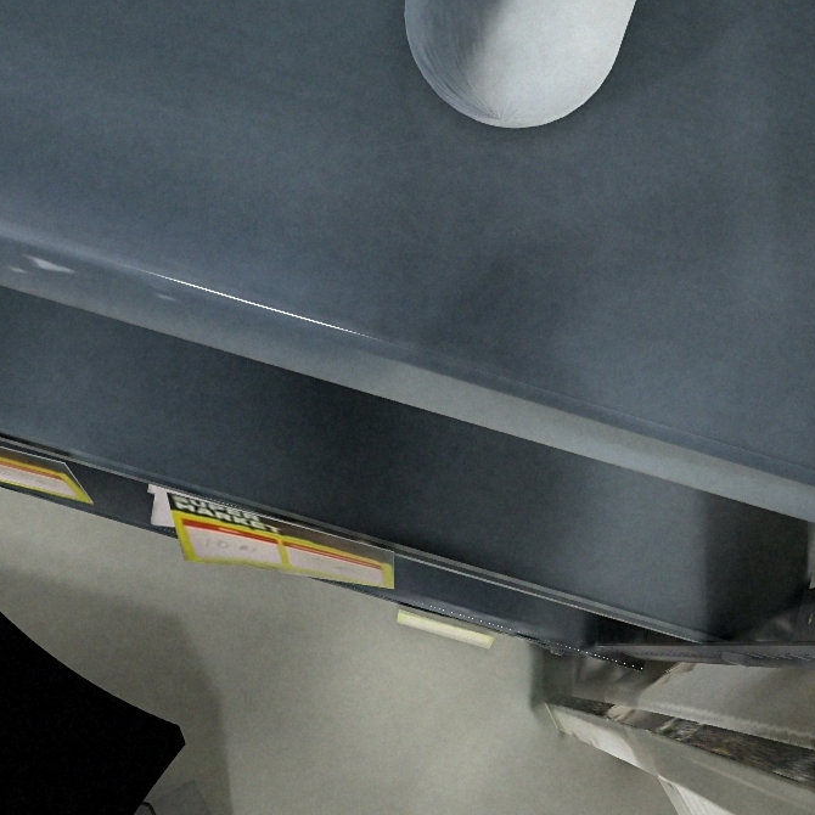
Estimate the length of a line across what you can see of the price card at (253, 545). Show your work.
Real span ≈ 10.4 cm
Edges: (175, 525), (393, 581)
Span in the image = √((393 − 175)² + (581 − 525)²) = 225 px
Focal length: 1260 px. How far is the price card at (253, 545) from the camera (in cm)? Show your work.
Depth = focal length × real span / span in the image = 1260 × 10.4 / 225 = 58.2 cm
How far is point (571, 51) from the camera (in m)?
0.162
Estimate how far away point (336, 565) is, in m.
0.585
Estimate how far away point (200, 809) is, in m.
1.219
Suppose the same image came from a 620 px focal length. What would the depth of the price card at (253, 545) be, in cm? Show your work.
Depth = focal length × real span / span in the image = 620 × 10.4 / 225 = 28.7 cm
